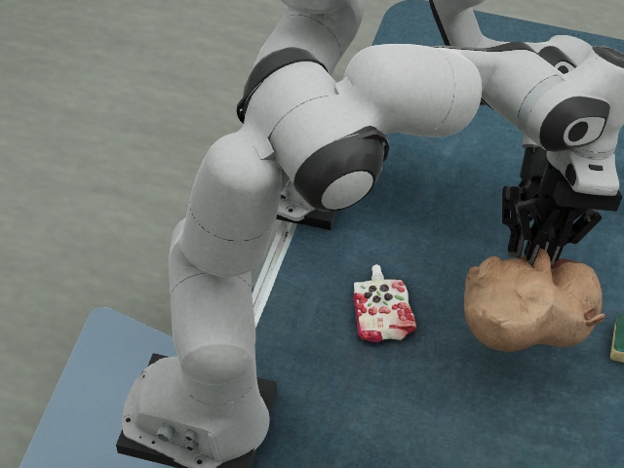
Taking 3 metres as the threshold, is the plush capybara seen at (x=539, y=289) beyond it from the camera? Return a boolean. False
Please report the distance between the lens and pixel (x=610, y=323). 2.36 metres.
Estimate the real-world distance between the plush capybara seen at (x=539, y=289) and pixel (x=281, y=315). 0.46 metres.
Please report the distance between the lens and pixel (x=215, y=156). 1.73 metres.
